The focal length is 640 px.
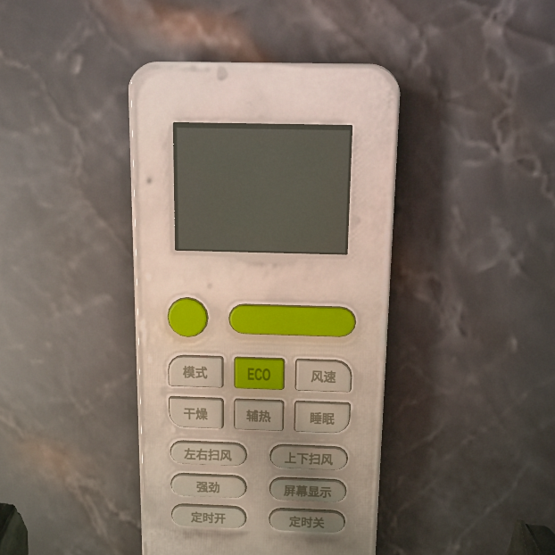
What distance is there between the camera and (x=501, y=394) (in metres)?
0.156

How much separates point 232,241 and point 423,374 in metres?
0.059

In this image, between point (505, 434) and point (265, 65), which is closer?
point (265, 65)

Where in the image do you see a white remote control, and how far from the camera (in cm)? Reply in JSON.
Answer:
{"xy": [290, 211], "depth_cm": 13.2}

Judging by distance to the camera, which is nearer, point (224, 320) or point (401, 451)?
point (224, 320)

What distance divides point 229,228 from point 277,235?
1.0 centimetres

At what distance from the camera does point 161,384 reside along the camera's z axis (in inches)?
5.55

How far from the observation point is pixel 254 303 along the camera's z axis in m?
0.136

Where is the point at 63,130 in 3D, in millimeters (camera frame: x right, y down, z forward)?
(-50, -34, 149)

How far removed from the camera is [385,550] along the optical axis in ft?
0.545

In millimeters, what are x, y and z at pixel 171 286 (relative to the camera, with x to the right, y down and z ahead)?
(-23, 2, 136)

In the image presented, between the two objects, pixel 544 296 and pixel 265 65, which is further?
pixel 544 296

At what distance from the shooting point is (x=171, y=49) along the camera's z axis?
0.144 metres

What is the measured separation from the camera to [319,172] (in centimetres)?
13.0

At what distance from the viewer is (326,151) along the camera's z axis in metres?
0.129

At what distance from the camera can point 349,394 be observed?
139 mm

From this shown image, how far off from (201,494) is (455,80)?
0.110 m
